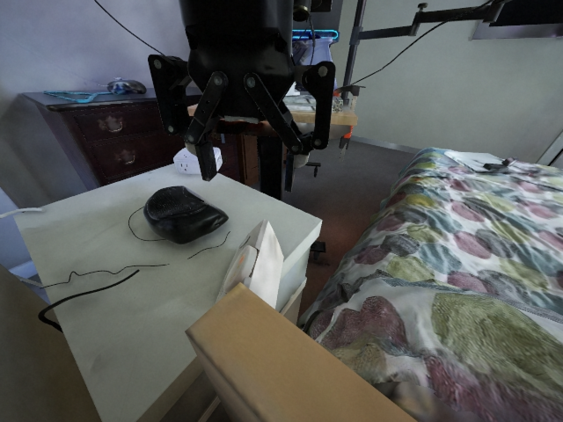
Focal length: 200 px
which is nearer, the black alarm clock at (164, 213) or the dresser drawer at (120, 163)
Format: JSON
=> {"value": "black alarm clock"}
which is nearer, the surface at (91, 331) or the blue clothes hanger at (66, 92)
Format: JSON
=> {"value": "surface at (91, 331)"}
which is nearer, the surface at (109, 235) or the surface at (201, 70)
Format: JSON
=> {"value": "surface at (201, 70)"}
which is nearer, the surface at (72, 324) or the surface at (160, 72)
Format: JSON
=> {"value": "surface at (160, 72)"}
